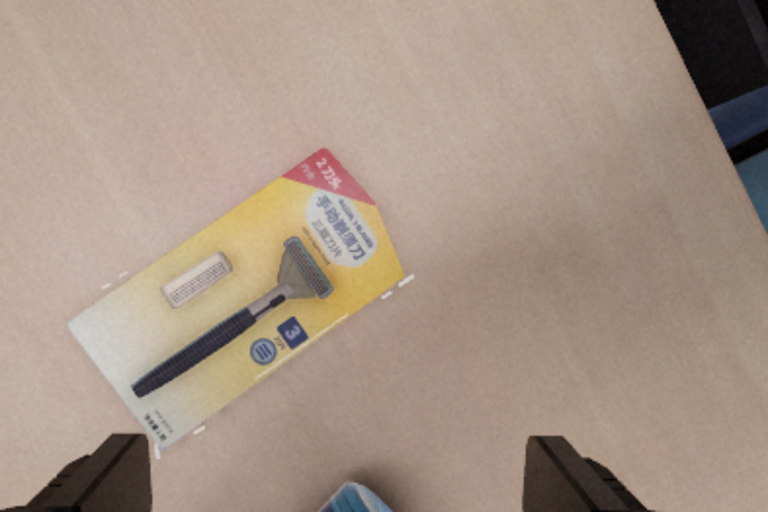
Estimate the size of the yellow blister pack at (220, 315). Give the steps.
Real size ≈ 18.8 cm
Edge pixels: (113, 389), (376, 209)
Apparent size = √((376 − 113)² + (389 − 209)²) = 319 px
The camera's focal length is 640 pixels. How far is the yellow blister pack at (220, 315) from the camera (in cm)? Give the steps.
Depth = focal length × real size ÷ apparent size = 640 × 18.8 ÷ 319 = 37.7 cm
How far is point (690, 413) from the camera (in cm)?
40.3
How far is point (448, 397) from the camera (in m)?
0.391
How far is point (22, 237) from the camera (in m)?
0.365
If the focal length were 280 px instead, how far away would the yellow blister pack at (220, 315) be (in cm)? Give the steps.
Depth = focal length × real size ÷ apparent size = 280 × 18.8 ÷ 319 = 16.5 cm
